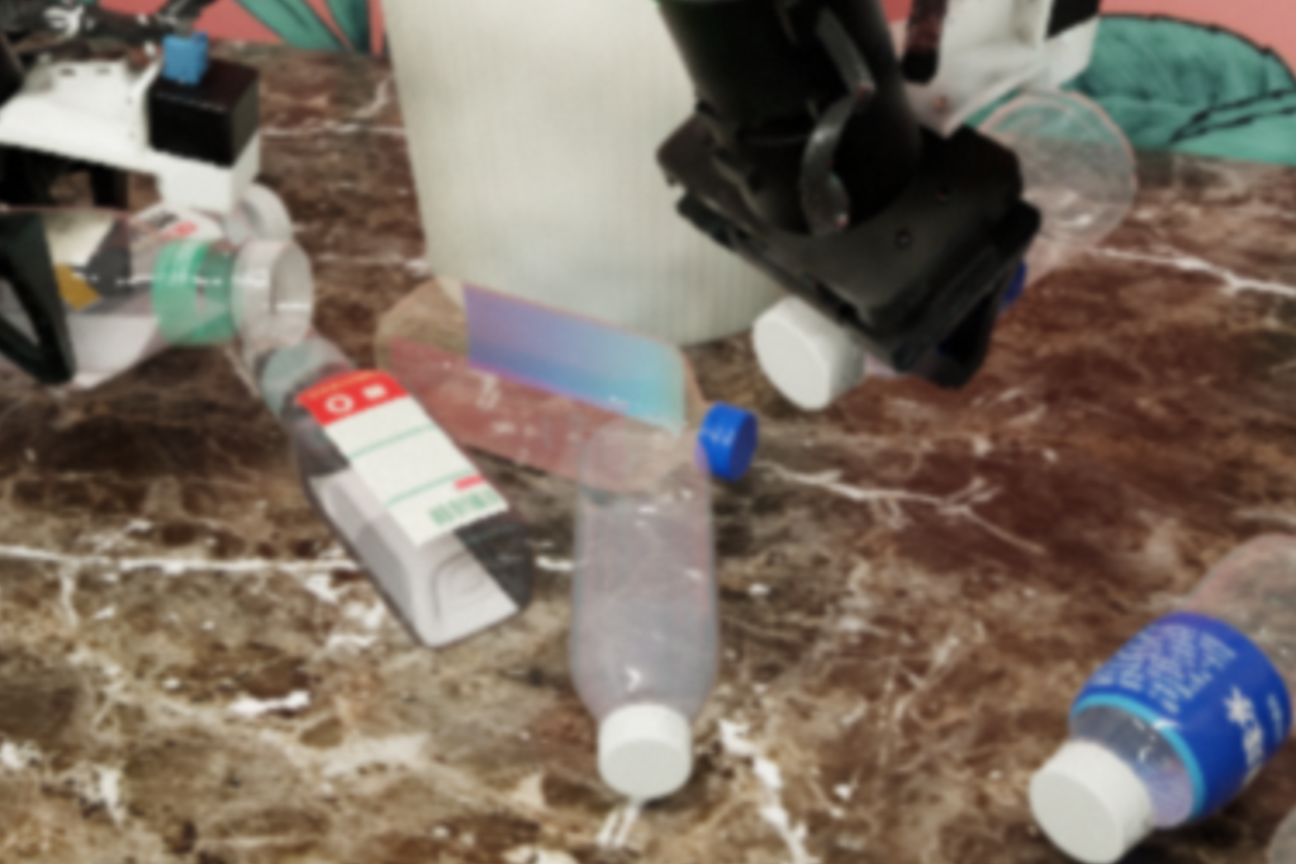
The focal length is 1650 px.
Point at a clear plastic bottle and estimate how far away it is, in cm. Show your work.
Location: (164, 302)
Endpoints: (117, 211), (117, 372)
Size in pixels = 372 - 211 = 161 px
Real size ≈ 6.2 cm
Distance from the camera = focal length × real size / size in pixels = 1650 × 6.2 / 161 = 63.5 cm
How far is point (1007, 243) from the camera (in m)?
0.504
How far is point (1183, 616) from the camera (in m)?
0.583
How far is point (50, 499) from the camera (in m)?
0.745
